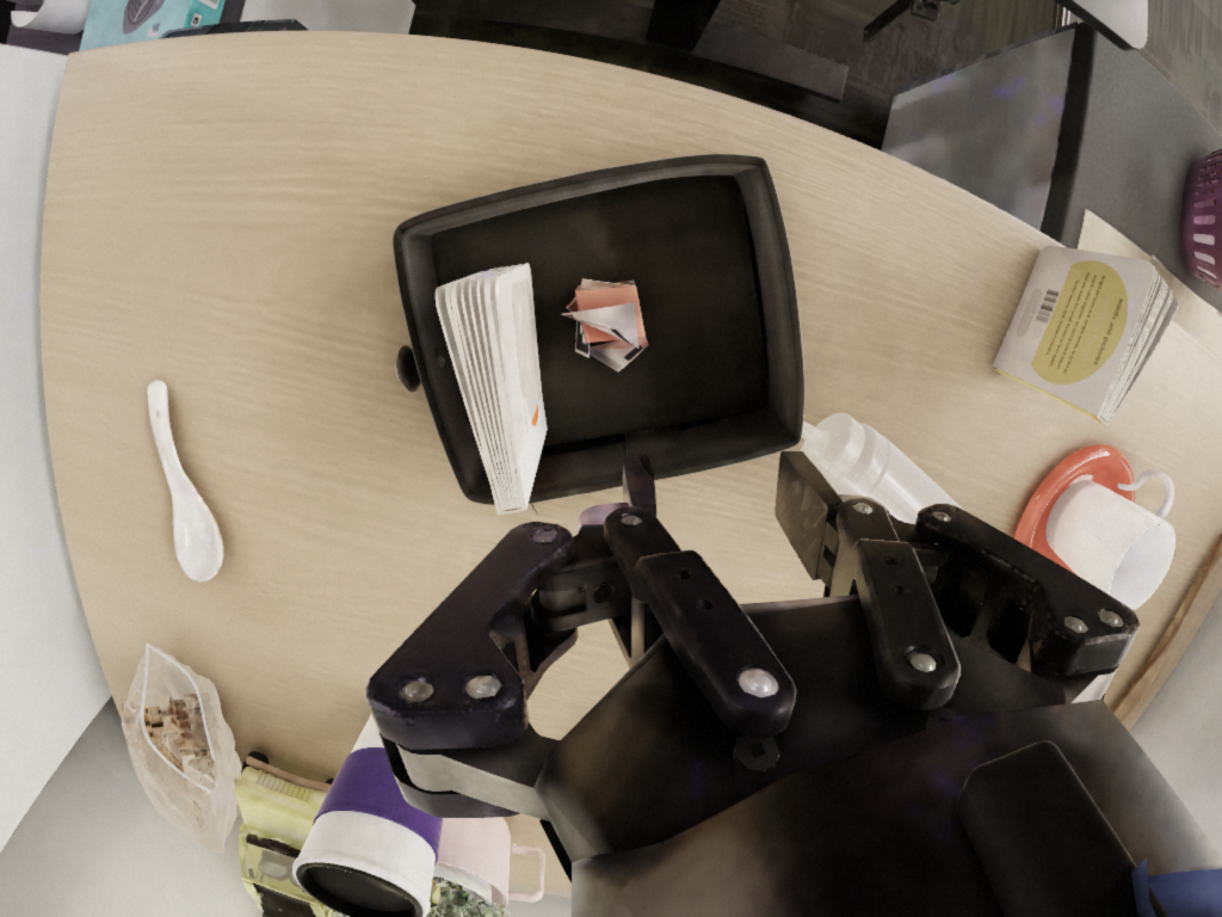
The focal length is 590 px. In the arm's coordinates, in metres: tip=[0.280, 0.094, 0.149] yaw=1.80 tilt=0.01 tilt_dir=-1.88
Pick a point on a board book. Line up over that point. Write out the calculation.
Board book: pixel (1096, 321)
Where the gripper would land: (663, 367)
Gap right in the image ≈ 0.231 m
Gap up in the image ≈ 0.046 m
Image right, in the arm's axes = (cos(yaw), sin(yaw)) = (cos(1.80), sin(1.80)) = (-0.227, 0.974)
Image up, in the arm's axes = (-sin(yaw), cos(yaw)) = (-0.974, -0.227)
Move = gap right × image right + gap up × image up = 0.231 × (-0.227, 0.974) + 0.046 × (-0.974, -0.227) = (-0.097, 0.215) m
New position = tip + move = (0.280, 0.094) + (-0.097, 0.215) = (0.183, 0.309) m
Distance to move = √((-0.097)² + 0.215²) = 0.236 m
Lined up to begin with (within 0.02 m)? 0.236 ≥ 0.02, so no
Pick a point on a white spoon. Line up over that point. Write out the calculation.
White spoon: pixel (199, 534)
Where the gripper would land: (663, 367)
Gap right in the image ≈ -0.325 m
Gap up in the image ≈ -0.105 m
Image right, in the arm's axes = (cos(yaw), sin(yaw)) = (cos(1.80), sin(1.80)) = (-0.227, 0.974)
Image up, in the arm's axes = (-sin(yaw), cos(yaw)) = (-0.974, -0.227)
Move = gap right × image right + gap up × image up = -0.325 × (-0.227, 0.974) + (-0.105) × (-0.974, -0.227) = (0.176, -0.293) m
New position = tip + move = (0.280, 0.094) + (0.176, -0.293) = (0.456, -0.199) m
Distance to move = √(0.176² + (-0.293)²) = 0.342 m
Lined up to begin with (within 0.02 m)? 0.342 ≥ 0.02, so no
